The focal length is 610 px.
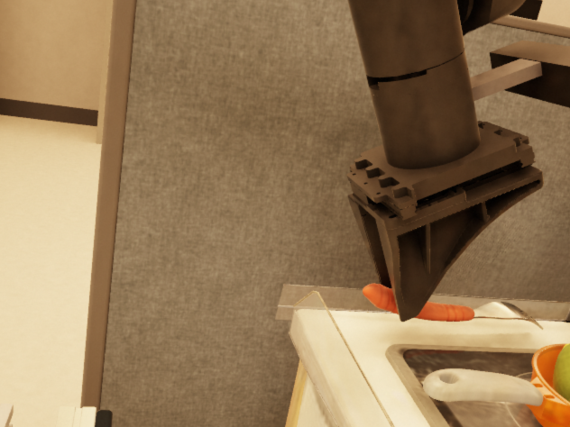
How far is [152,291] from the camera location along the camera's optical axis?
1.801 feet

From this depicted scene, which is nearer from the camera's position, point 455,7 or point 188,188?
point 455,7

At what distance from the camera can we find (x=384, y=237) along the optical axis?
0.361 meters

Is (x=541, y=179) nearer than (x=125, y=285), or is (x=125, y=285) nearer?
(x=541, y=179)

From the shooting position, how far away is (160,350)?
0.567 m

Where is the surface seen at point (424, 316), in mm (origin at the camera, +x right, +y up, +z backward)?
(92, -68, -406)

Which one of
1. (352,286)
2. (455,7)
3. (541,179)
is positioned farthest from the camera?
(352,286)

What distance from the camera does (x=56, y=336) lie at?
1.552 metres

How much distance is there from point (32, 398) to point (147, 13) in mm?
1089

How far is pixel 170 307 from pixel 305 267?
13.0 centimetres

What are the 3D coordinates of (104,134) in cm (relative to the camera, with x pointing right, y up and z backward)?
(-14.8, 6.5, -50.1)

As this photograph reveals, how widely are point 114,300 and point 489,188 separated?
340 millimetres

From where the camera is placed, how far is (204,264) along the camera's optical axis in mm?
553

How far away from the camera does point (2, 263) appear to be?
6.158ft

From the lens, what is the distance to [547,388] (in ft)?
1.060

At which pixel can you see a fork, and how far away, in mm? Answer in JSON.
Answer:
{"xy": [466, 313], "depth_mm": 418}

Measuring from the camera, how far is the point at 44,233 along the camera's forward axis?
214.3cm

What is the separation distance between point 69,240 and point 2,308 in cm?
52.3
